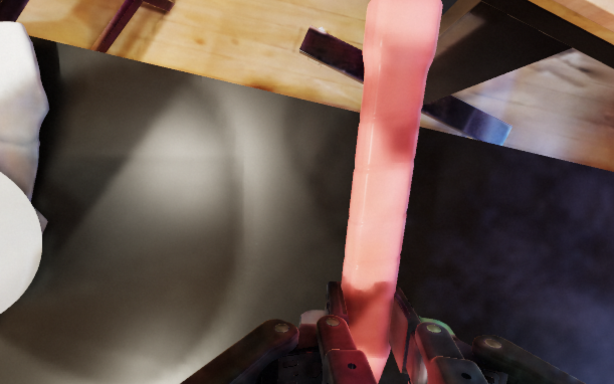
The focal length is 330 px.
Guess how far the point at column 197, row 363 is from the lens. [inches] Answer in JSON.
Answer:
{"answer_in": 12.1}
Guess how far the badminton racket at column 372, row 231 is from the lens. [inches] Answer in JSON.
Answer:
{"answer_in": 5.4}
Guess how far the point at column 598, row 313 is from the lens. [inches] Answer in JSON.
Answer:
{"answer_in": 11.8}
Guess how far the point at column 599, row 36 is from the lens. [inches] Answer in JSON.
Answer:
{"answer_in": 12.3}
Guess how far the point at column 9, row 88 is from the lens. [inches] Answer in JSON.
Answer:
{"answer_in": 10.2}
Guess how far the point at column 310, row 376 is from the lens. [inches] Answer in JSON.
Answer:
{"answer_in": 4.4}
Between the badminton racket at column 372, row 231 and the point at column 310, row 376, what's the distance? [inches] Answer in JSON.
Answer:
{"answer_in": 2.4}
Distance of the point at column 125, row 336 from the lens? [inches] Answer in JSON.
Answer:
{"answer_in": 11.9}
